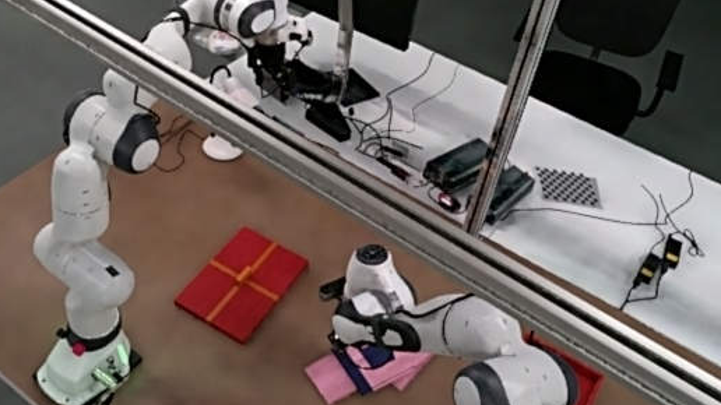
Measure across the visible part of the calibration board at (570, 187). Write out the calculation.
Physical size ≈ 18.7 cm
Endpoints: (541, 183), (599, 192)
Size in pixels = sqrt((599 - 541)^2 + (192 - 183)^2) = 59 px
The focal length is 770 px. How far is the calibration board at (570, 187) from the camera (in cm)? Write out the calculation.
Depth = focal length * physical size / size in pixels = 770 * 18.7 / 59 = 244.1 cm
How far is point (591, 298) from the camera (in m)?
2.152
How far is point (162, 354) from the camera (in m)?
1.926
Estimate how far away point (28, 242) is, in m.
2.159
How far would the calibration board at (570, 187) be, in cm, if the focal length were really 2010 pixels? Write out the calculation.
Depth = focal length * physical size / size in pixels = 2010 * 18.7 / 59 = 637.1 cm
